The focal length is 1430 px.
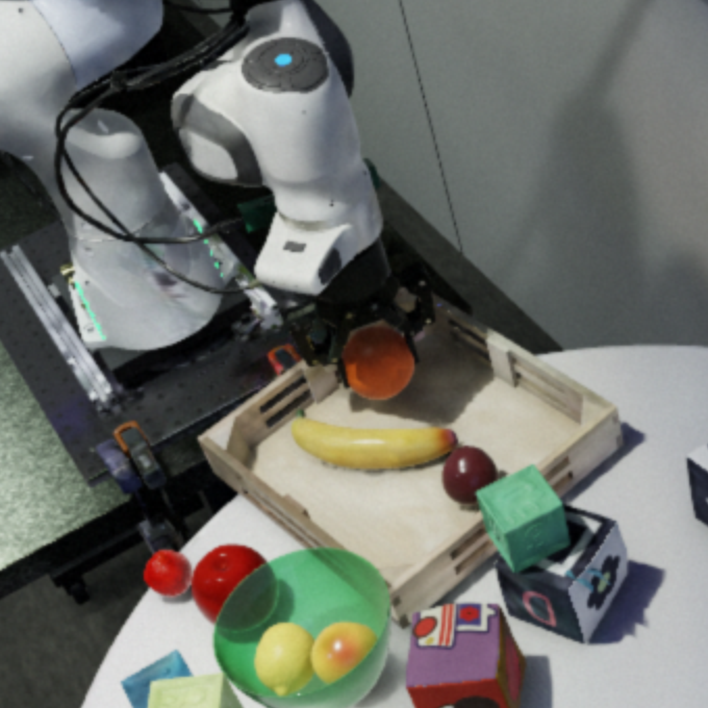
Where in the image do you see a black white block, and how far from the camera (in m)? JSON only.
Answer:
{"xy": [573, 571], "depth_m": 1.144}

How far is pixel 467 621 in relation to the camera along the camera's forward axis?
1.13 meters

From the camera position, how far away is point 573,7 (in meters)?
2.23

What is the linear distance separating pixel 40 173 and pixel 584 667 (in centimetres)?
72.3

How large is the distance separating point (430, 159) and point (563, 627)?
6.946 ft

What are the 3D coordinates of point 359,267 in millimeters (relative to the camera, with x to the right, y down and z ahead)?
(6, -76, 1305)

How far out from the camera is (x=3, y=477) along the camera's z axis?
157.4 centimetres

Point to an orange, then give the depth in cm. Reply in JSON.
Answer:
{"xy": [367, 355], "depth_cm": 139.5}

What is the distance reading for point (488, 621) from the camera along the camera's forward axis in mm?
1127

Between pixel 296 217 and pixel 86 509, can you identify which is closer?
pixel 296 217

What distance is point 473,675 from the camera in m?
1.09

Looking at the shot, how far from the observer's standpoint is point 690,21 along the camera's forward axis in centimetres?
194.4

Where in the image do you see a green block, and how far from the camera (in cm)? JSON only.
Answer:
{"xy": [523, 540], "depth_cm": 114.1}

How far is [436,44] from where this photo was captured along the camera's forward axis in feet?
9.29

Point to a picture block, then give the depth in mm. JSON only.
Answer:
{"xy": [444, 654], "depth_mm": 1110}

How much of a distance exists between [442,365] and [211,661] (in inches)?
15.58

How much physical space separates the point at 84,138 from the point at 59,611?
1587 millimetres

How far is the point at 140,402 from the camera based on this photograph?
1.59m

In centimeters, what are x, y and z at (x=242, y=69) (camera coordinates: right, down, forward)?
(-8.8, -22.7, 120.7)
